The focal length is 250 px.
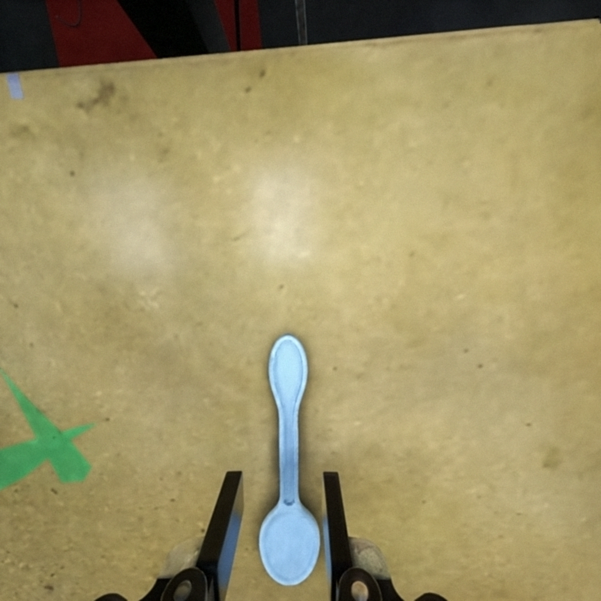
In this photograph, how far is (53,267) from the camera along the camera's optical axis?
12.3 cm

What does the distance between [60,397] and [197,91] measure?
6.68 inches

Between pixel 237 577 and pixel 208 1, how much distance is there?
531 millimetres

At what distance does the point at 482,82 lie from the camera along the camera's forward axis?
0.11 m

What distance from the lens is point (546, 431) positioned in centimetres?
13.8

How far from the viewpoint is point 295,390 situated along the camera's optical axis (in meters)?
0.13

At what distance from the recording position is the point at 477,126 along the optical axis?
11.2cm

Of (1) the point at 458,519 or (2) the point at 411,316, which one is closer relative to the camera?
(2) the point at 411,316

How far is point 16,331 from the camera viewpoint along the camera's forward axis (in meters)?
0.13

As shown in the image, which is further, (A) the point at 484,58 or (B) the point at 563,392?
(B) the point at 563,392

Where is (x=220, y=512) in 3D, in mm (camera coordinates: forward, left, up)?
(95, 30, -81)

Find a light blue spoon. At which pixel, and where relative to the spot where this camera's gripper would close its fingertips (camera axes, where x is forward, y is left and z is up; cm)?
[291,549], offset (3.1, -0.3, -6.0)

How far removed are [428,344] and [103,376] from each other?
0.17 m

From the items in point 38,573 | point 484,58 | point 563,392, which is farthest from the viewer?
point 38,573

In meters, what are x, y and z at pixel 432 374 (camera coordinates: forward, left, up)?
(0.133, -0.070, -0.039)

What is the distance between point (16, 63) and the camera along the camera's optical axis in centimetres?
74.3

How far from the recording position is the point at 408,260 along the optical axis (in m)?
0.12

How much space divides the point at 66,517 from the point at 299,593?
0.15 meters
